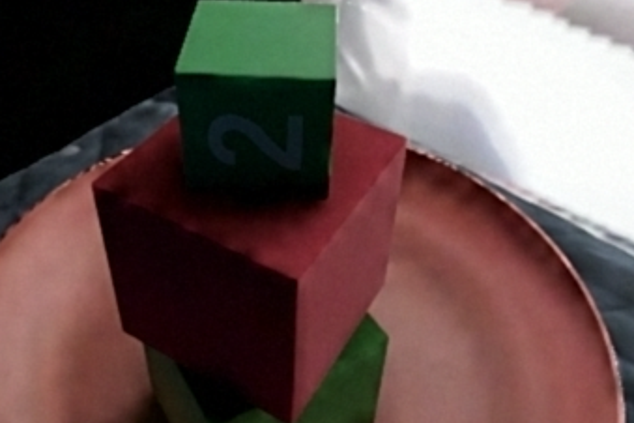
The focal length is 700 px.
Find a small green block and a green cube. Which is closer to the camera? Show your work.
Small green block: at (238, 49), depth ≈ 12.8 cm
Green cube: at (204, 412), depth ≈ 15.8 cm
Comparison: 12.8 < 15.8
Answer: small green block
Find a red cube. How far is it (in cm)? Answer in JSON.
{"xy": [210, 298], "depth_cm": 14.3}
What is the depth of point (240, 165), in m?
0.135
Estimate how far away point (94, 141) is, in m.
0.328
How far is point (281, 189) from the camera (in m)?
0.138
